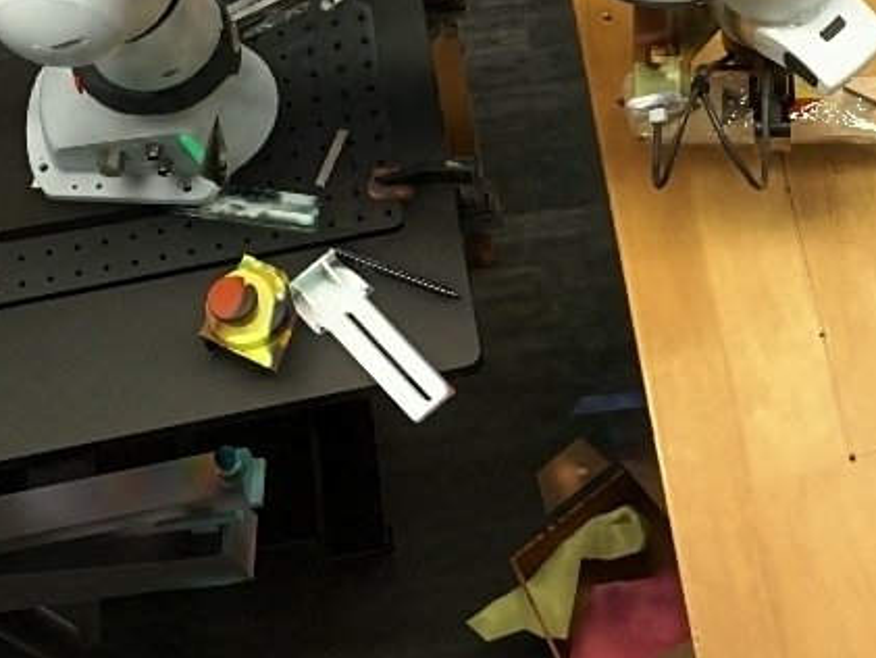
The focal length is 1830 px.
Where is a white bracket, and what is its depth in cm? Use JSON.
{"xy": [325, 294], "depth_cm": 158.6}
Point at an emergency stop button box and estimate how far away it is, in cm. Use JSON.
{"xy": [250, 321], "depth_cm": 150.7}
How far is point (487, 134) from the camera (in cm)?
251.5
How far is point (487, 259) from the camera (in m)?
1.77
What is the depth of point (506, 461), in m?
2.31
